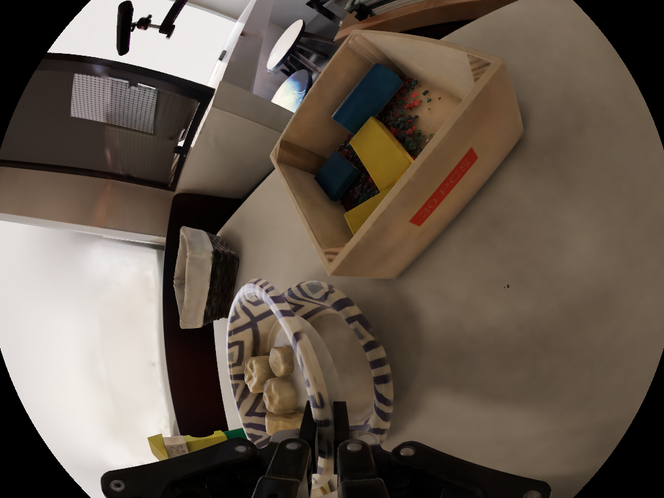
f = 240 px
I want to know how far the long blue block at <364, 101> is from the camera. Roughly 0.156 m
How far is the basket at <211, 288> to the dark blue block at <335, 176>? Roughly 0.273 m
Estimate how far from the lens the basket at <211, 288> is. Roughly 0.336 m
